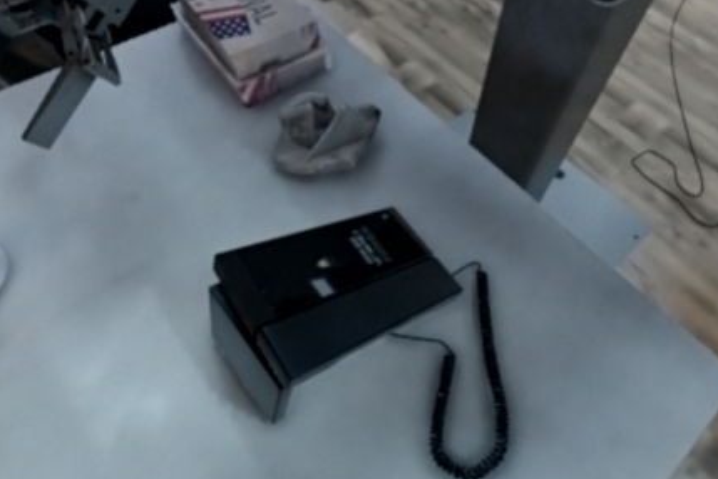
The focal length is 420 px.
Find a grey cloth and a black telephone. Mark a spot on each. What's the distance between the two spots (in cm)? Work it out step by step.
Grey cloth: at (337, 146), depth ≈ 47.2 cm
Black telephone: at (236, 322), depth ≈ 32.5 cm
Gap in the image plane ≈ 17.9 cm
Depth gap = 47.2 - 32.5 = 14.7 cm
Straight-line distance = sqrt(gap in the image plane^2 + depth gap^2) = sqrt(17.9^2 + 14.7^2) = 23.2 cm
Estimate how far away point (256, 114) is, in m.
0.537
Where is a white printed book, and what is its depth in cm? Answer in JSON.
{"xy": [273, 17], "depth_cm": 52.3}
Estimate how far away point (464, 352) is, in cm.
40.8
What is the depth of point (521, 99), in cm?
61.5
